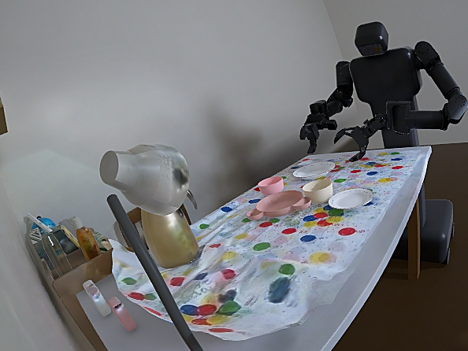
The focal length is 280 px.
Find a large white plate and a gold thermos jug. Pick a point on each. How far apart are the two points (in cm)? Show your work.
Large white plate: at (328, 166), depth ≈ 124.5 cm
Gold thermos jug: at (169, 252), depth ≈ 77.1 cm
Gap in the image plane ≈ 67.4 cm
Depth gap = 124.5 − 77.1 = 47.4 cm
Straight-line distance = √(gap in the image plane² + depth gap²) = √(67.4² + 47.4²) = 82.4 cm
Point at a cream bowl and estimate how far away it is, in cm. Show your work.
Position in the image: (317, 192)
Edge pixels: (303, 191), (332, 191)
Size in pixels = 332 − 303 = 29 px
Actual size ≈ 9.9 cm
Distance = focal length × actual size ÷ size in pixels = 280 × 9.9 ÷ 29 = 95.6 cm
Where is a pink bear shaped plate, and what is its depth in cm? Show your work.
Position in the image: (263, 206)
Edge pixels: (246, 212), (307, 197)
Size in pixels = √((307 − 246)² + (212 − 197)²) = 63 px
Actual size ≈ 22.0 cm
Distance = focal length × actual size ÷ size in pixels = 280 × 22.0 ÷ 63 = 97.8 cm
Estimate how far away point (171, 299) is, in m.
0.375
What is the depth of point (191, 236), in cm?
81.7
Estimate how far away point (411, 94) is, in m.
1.074
